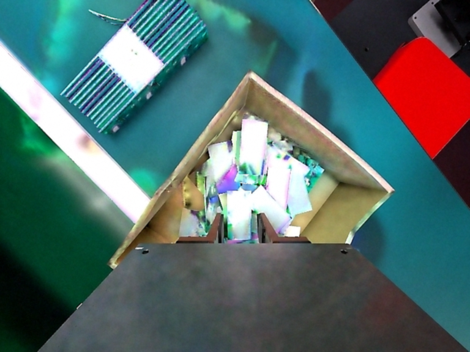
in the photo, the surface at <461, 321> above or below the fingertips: Below
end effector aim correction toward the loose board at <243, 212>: Right 0.3 cm and up 0.9 cm
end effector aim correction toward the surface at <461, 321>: Right 32.4 cm and down 17.0 cm
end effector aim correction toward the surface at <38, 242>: Left 27.9 cm and down 5.1 cm
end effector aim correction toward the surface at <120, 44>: Left 13.2 cm and up 19.4 cm
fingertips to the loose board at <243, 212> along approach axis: 1.0 cm
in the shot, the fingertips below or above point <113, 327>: Above
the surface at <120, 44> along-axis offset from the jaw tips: 4.3 cm
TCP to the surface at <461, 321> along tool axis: 3.9 cm
